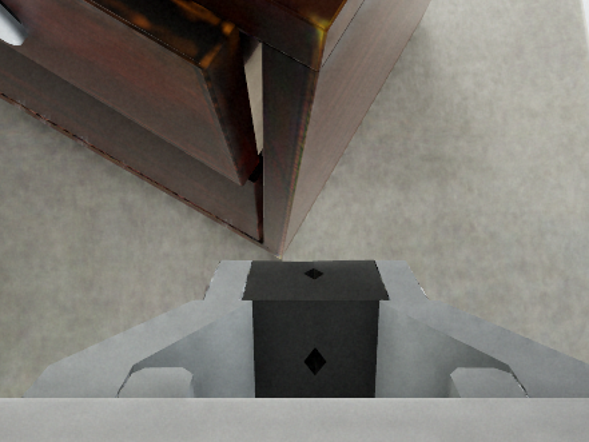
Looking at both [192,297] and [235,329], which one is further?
[192,297]

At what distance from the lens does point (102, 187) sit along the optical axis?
0.281 metres

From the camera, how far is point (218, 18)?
0.275ft

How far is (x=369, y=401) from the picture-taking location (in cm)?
3.0

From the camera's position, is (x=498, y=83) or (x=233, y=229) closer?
(x=233, y=229)

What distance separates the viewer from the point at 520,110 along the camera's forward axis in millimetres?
307

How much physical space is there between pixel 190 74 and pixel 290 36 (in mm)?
21

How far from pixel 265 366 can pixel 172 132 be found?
3.78 inches

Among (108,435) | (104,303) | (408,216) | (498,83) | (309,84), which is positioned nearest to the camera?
(108,435)

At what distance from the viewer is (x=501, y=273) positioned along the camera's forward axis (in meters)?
0.282

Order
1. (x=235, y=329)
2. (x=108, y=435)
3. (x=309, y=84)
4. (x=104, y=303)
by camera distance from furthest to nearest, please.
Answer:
(x=104, y=303), (x=309, y=84), (x=235, y=329), (x=108, y=435)

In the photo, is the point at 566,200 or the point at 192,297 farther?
the point at 566,200

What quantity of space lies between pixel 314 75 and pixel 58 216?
0.234 m

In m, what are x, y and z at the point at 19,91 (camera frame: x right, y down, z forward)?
(-0.133, -0.063, 0.243)

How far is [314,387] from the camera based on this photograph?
67mm

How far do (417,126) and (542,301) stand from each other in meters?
0.124

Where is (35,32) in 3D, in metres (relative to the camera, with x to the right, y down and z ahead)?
(-0.066, -0.048, 0.127)

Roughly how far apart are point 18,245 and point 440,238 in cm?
23.3

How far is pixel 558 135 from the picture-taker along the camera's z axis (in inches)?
11.97

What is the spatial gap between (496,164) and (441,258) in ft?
0.224

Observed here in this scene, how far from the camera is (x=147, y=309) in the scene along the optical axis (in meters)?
0.267

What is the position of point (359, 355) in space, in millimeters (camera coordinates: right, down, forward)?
(9, 18, 65)

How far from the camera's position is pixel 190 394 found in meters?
0.044
